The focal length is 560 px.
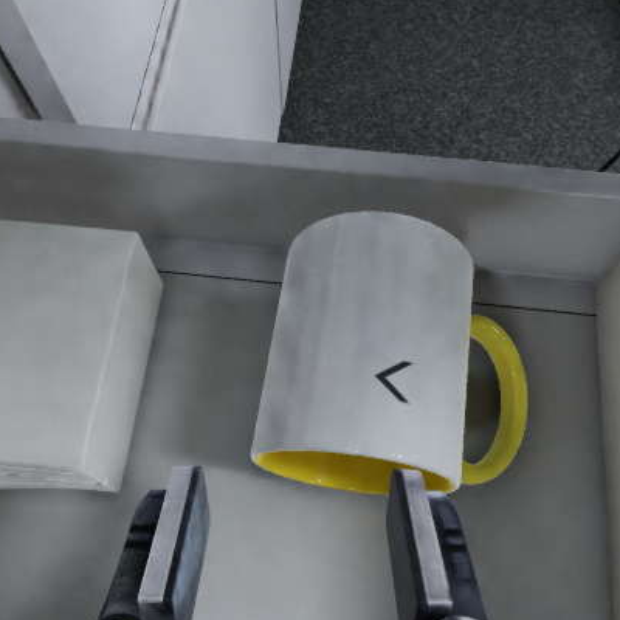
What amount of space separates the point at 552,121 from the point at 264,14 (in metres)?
0.738

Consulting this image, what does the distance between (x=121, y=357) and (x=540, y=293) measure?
0.693ft

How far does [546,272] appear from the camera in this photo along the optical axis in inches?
11.68

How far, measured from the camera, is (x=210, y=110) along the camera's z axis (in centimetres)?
56.9

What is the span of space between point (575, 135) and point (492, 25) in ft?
1.150

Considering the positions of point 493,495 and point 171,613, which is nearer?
point 171,613

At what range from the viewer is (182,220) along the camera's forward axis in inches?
11.58

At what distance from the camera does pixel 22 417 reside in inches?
8.58

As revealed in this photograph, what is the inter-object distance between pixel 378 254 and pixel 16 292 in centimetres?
15.4

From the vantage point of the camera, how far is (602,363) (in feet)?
0.912

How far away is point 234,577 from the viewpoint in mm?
236

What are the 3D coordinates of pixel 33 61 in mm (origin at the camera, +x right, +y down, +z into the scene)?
(-126, -111, 271)

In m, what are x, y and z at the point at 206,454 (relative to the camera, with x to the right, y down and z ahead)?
(-0.049, 0.069, 0.260)

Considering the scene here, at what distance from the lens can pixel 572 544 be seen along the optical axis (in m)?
0.242

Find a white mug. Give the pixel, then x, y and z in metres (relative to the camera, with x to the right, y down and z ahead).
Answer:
(369, 306), at (0.021, -0.001, 0.203)

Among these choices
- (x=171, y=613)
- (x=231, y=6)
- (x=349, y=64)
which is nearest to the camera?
(x=171, y=613)

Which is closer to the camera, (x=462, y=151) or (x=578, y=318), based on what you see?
(x=578, y=318)

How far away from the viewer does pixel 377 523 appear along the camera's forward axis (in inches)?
9.70
